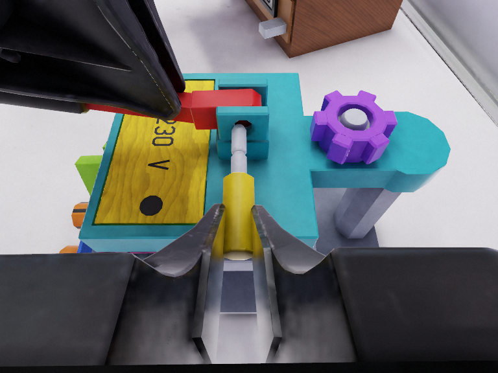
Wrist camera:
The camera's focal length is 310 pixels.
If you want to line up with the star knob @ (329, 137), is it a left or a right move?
Looks like right.
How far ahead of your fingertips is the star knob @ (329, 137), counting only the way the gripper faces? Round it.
Still 5 cm.
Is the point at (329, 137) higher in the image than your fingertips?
Yes.
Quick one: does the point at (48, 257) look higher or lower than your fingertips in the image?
In the image, the point at (48, 257) appears lower than the fingertips.
